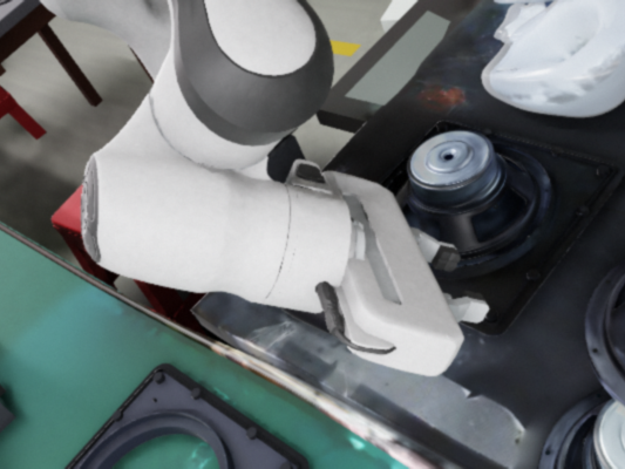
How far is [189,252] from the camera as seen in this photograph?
1.654 ft

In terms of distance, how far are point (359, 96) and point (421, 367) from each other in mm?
754

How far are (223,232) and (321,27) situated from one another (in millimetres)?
144

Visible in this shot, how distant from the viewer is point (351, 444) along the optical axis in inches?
32.47

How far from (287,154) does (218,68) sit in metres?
0.754

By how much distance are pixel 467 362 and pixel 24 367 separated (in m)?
0.636

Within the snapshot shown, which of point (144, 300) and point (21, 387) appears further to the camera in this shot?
point (144, 300)

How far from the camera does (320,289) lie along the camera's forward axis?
53.2 cm

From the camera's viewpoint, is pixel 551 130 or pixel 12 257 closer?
pixel 551 130

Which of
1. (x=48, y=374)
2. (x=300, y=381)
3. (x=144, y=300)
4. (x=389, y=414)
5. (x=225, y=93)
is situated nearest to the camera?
(x=225, y=93)

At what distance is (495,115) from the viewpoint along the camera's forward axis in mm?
1074

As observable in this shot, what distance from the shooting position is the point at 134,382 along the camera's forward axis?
1.002 metres

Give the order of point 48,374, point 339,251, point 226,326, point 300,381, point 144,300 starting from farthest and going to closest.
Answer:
1. point 144,300
2. point 48,374
3. point 226,326
4. point 300,381
5. point 339,251

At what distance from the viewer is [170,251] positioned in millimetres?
501

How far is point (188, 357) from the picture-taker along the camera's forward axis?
39.24 inches

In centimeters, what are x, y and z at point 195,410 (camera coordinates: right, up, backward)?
(-13.7, -20.6, -91.6)

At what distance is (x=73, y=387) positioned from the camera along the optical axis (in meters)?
1.038

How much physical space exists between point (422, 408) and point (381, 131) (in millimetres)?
465

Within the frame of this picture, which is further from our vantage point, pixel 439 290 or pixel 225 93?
pixel 439 290

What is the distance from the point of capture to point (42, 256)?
4.152 ft

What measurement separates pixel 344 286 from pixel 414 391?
1.044 ft

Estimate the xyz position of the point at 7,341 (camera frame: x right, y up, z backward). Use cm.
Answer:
(-44.9, -15.8, -115.4)

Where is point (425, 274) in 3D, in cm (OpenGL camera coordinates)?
(8.1, -2.9, -56.7)
